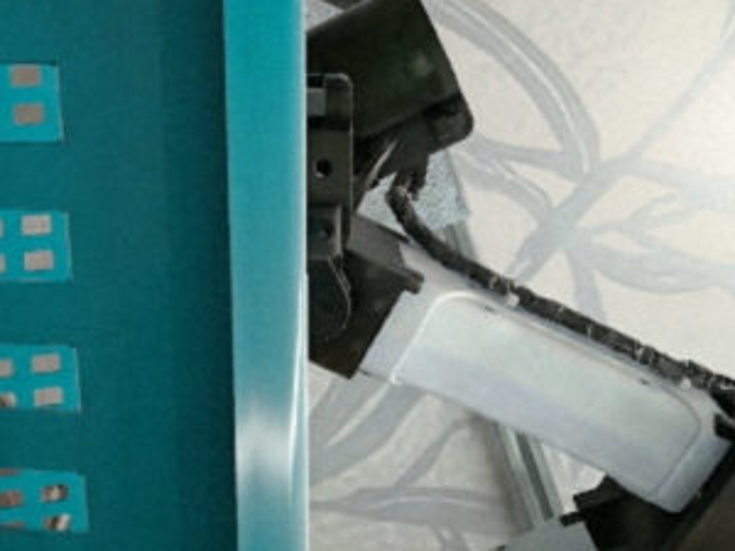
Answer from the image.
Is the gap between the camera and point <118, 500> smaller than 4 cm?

No

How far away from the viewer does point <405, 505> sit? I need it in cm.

Roughly 94.7 cm

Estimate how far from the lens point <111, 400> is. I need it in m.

Roughly 0.082 m

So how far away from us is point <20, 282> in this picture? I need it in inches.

Roughly 3.1 in

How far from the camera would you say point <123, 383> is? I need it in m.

Roughly 0.081 m

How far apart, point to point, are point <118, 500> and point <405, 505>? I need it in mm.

Roughly 883 mm

